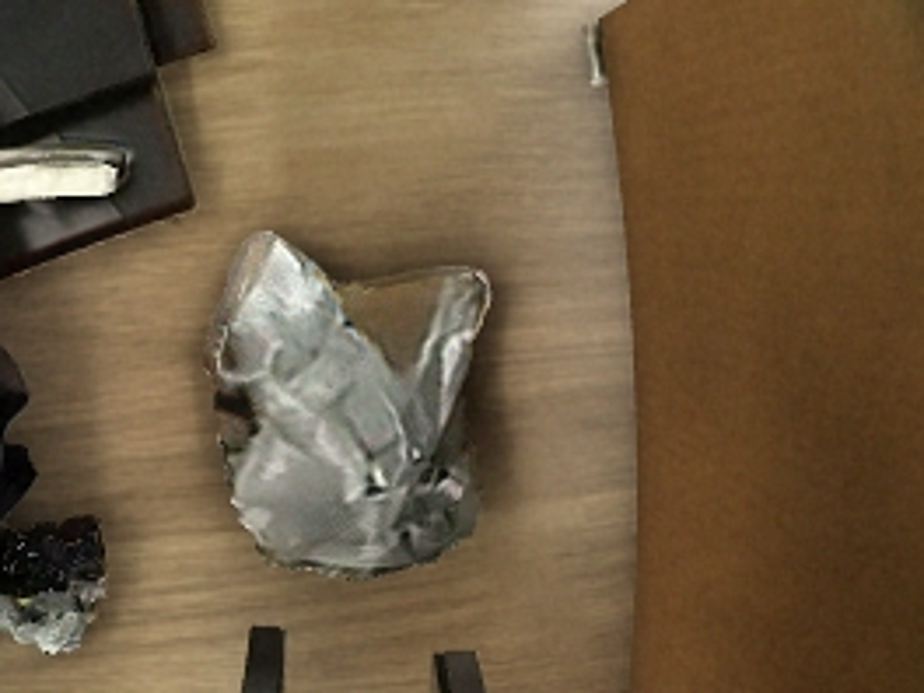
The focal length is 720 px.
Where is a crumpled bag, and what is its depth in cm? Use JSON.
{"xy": [323, 362], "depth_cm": 27.6}
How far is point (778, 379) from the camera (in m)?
0.20
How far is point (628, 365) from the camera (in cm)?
31.5
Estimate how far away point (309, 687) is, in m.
0.34
